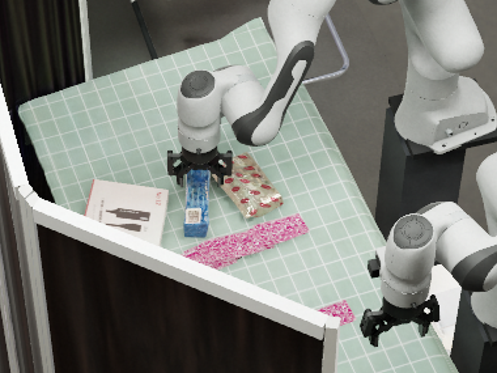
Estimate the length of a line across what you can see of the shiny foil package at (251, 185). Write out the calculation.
Physical size: about 9.1 cm
Edges: (232, 200), (265, 175)
Apparent size = sqrt((265 - 232)^2 + (200 - 175)^2) = 41 px
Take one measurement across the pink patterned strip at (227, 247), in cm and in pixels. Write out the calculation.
Physical size: about 8.1 cm
Edges: (206, 252), (243, 244)
Apparent size = sqrt((243 - 206)^2 + (252 - 244)^2) = 38 px
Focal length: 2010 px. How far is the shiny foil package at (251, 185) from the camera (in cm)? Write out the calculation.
Depth = focal length * physical size / apparent size = 2010 * 9.1 / 41 = 446.1 cm
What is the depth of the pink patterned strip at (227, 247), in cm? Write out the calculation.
Depth = focal length * physical size / apparent size = 2010 * 8.1 / 38 = 428.4 cm
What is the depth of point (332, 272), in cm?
423.4
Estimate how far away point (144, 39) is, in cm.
558.6
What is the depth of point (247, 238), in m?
4.29
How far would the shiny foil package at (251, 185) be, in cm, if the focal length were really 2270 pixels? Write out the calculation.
Depth = focal length * physical size / apparent size = 2270 * 9.1 / 41 = 503.8 cm
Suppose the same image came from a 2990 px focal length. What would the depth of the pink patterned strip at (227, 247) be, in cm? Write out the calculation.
Depth = focal length * physical size / apparent size = 2990 * 8.1 / 38 = 637.3 cm
